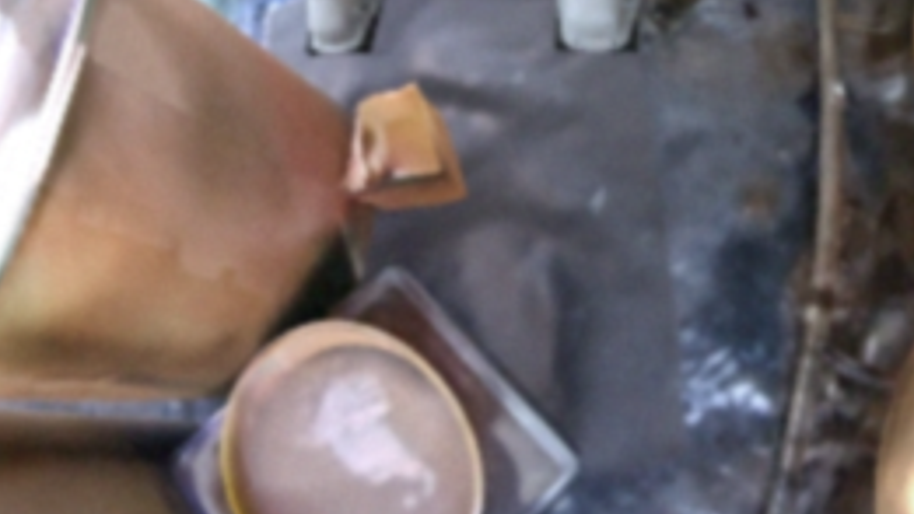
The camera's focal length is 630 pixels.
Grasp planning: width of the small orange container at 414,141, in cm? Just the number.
21.5
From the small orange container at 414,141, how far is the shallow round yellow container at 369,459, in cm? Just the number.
67.3
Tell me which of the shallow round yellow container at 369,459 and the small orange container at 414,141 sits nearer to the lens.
shallow round yellow container
